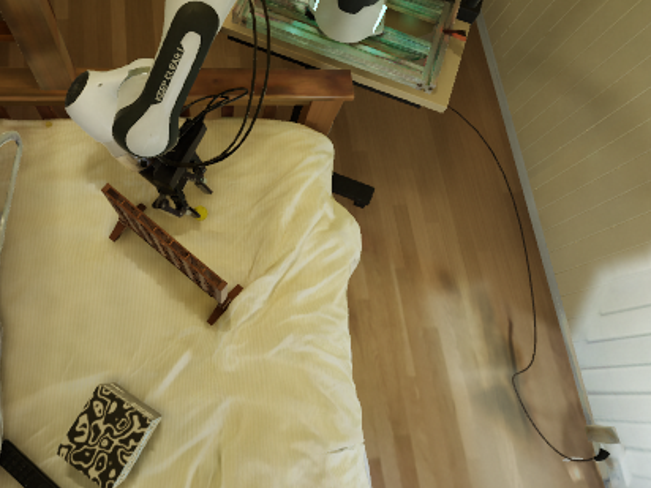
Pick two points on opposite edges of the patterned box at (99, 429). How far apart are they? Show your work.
Real size ≈ 12.7 cm
Edges: (77, 415), (138, 454)
Size in pixels = √((138 - 77)² + (454 - 415)²) = 72 px
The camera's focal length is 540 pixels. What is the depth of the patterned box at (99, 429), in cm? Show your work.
Depth = focal length · real size / size in pixels = 540 · 12.7 / 72 = 95.2 cm
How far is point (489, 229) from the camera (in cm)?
205.9
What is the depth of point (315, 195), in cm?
114.7
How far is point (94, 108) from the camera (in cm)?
86.0
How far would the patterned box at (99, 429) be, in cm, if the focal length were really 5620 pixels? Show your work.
Depth = focal length · real size / size in pixels = 5620 · 12.7 / 72 = 991.3 cm
